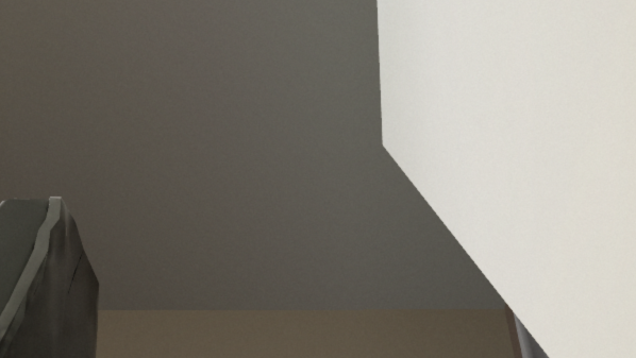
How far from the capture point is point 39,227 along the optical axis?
0.271ft

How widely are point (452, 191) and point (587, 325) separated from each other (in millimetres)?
24

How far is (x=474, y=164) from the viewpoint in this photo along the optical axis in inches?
1.57

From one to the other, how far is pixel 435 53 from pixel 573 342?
0.093 ft

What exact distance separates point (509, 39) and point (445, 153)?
0.018 meters

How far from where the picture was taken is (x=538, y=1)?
28mm

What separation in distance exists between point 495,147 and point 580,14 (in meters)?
0.012

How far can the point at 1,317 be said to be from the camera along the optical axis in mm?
71

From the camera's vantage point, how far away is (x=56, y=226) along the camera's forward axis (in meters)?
0.083

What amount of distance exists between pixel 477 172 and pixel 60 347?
0.162 ft

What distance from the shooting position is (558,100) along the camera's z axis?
0.026m

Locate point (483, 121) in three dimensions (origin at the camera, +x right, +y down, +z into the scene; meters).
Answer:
(0.005, -0.002, 0.038)

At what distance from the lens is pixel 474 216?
40 mm

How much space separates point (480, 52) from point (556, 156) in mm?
12

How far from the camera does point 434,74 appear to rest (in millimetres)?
53

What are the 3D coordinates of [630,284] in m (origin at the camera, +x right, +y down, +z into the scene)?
(0.005, 0.002, 0.020)

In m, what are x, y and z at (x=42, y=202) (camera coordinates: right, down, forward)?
(-0.019, 0.002, 0.087)

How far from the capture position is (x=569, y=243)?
0.025 meters
